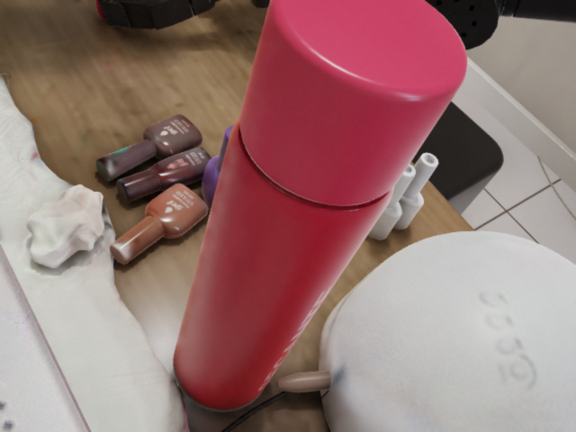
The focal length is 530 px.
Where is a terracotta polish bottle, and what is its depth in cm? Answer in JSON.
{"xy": [186, 213], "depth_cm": 36.5}
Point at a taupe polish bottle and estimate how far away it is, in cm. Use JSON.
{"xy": [175, 129], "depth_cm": 40.7}
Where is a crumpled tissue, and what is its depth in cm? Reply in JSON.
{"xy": [82, 207], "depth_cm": 33.2}
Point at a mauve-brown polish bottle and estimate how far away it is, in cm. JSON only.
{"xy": [193, 166], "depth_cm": 39.1}
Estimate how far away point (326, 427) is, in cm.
31.9
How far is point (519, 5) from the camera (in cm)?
47.3
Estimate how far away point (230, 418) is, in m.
0.31
